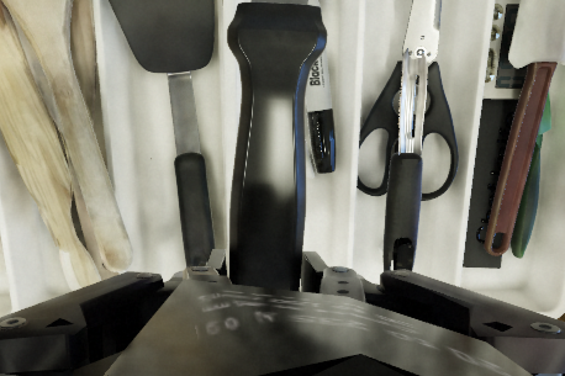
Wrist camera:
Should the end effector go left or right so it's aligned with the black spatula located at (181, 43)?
left
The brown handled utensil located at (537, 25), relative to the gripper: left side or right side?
right
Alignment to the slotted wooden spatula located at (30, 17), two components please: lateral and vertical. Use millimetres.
left by 153 millimeters, then up by 144 millimeters
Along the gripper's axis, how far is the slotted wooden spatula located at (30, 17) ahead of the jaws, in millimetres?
111 millimeters
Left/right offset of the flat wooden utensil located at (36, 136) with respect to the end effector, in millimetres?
left by 172 millimeters
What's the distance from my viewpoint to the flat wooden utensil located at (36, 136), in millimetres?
341 millimeters
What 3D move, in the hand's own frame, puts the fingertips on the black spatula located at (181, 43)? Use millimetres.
left by 59 millimeters, then up by 139 millimeters, then forward by 159 millimeters
